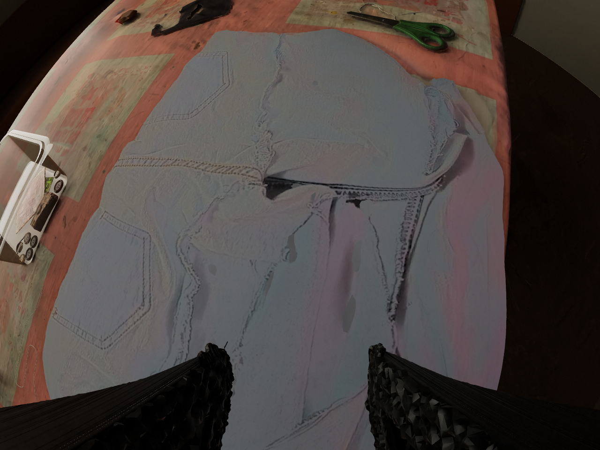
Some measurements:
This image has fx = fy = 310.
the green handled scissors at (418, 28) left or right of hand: right
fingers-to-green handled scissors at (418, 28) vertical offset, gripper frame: 0.222 m up
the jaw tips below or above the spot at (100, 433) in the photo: above
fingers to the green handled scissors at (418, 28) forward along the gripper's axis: 0.247 m
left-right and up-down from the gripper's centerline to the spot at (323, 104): 0.022 m to the right, 0.112 m up
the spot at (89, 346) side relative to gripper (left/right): left
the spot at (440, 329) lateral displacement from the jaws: 0.093 m to the right
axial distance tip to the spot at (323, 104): 0.201 m
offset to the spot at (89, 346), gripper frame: 0.186 m to the left, 0.090 m down, 0.117 m forward
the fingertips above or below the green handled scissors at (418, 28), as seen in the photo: below
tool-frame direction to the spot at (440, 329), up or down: down
